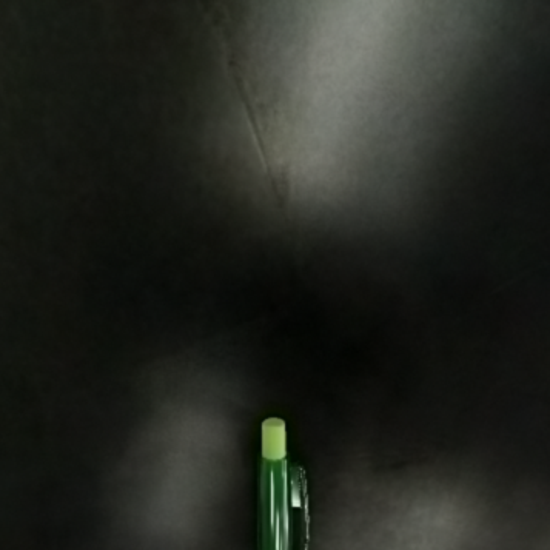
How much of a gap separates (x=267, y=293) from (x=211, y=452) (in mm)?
48

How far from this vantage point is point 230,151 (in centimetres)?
10.0

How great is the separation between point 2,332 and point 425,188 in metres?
0.111

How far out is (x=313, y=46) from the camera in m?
0.099

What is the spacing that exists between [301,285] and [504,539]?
10.0 centimetres

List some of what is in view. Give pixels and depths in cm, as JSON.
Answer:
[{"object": "green pen", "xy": [278, 515], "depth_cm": 9.3}]

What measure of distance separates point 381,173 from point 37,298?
8.9cm

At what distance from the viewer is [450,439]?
0.102 m

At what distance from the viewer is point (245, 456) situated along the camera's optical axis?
10.3 centimetres

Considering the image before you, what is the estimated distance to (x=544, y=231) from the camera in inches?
3.93

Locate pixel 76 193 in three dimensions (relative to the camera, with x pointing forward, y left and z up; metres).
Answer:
(0.101, 0.046, 0.015)

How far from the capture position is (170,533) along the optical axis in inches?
4.09

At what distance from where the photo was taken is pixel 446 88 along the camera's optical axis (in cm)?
9.9

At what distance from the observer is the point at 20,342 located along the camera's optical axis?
0.335 ft

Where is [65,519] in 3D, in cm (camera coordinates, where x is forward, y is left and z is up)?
(10.4, 6.4, -7.6)
